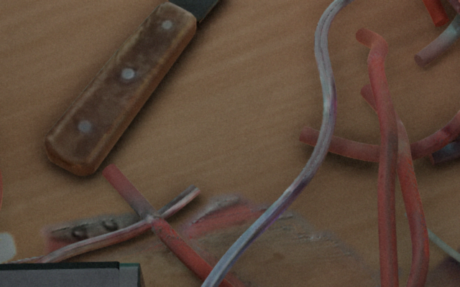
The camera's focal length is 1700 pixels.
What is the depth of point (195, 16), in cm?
79.0
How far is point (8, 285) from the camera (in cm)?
49.0
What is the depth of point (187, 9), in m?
0.79
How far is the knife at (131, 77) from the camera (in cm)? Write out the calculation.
Real size ≈ 2.5 cm
Edge pixels: (107, 60), (152, 93)
Size in the image = √((152 − 107)² + (93 − 60)²) = 56 px
Depth = focal length × real size / size in the image = 1700 × 2.5 / 56 = 75.9 cm
